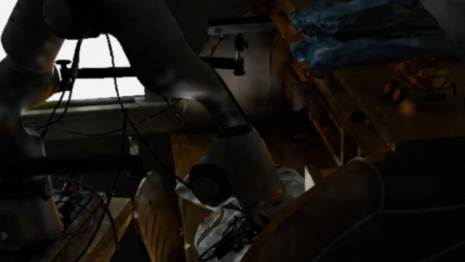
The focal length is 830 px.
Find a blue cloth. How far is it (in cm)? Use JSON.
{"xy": [343, 26], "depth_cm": 166.4}
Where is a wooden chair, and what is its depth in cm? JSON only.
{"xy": [149, 203], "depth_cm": 210.6}
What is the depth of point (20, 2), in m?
1.560
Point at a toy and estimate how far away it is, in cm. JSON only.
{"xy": [419, 89], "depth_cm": 142.3}
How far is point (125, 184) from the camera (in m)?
2.691
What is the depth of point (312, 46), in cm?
173.2
